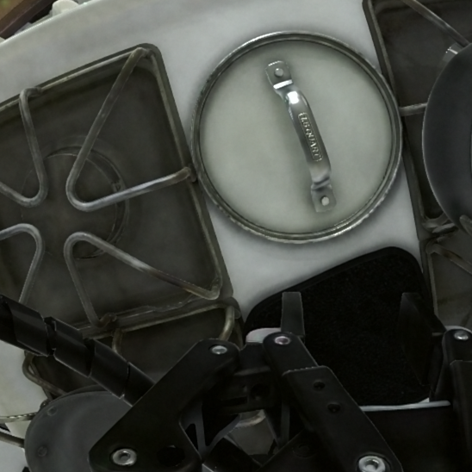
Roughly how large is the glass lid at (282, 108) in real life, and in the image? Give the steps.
Physical size ≈ 16.9 cm
Endpoints: (248, 41), (344, 232)
Size in pixels = √((344 - 248)² + (232 - 41)²) = 214 px
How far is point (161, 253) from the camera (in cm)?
35.4
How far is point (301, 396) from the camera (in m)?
0.09
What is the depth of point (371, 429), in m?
0.07
